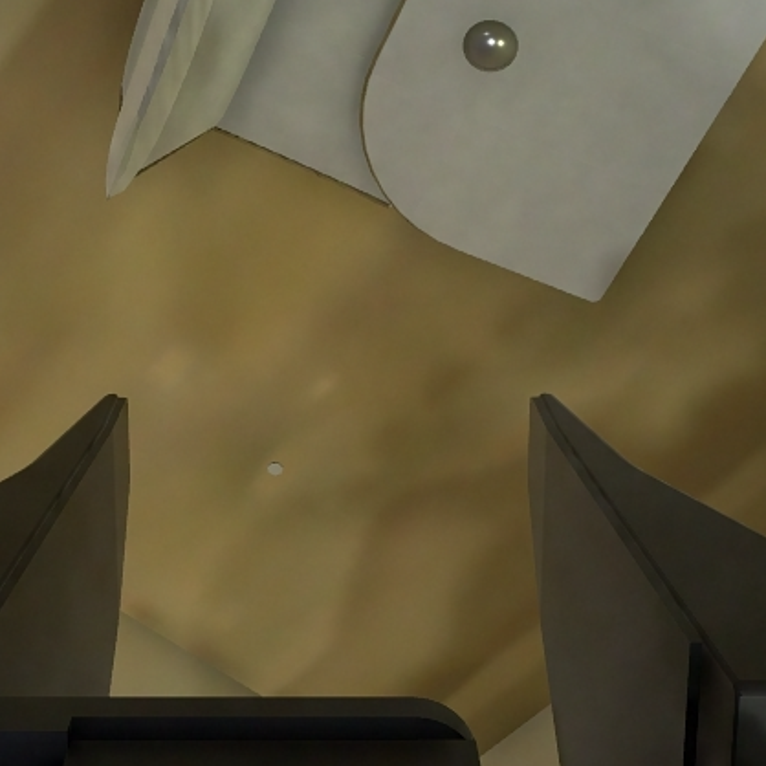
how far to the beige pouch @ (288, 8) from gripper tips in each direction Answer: 0.7 cm to the left; 4.8 cm up; 13.2 cm forward
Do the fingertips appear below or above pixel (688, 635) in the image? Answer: above
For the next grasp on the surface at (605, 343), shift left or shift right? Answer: right
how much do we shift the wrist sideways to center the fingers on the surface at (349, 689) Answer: 0.7 cm to the right
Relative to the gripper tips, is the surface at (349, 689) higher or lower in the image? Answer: lower
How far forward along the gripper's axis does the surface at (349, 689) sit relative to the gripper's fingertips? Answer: 20.3 cm
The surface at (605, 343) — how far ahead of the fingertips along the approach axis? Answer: 15.9 cm
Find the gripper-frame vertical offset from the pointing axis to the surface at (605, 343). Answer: 2.9 cm down
